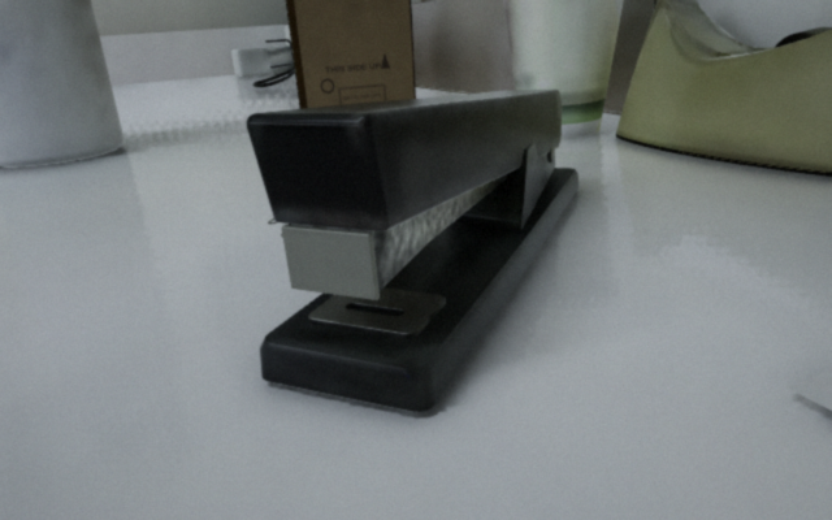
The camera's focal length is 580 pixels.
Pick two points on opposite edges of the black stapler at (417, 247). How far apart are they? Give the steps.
Actual size ≈ 5.9 cm
Opposite edges: (409, 99), (427, 410)
Apparent size = sqrt((427 - 409)^2 + (410 - 99)^2) = 312 px
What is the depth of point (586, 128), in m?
0.363
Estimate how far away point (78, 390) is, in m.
0.129
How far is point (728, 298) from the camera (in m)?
0.149
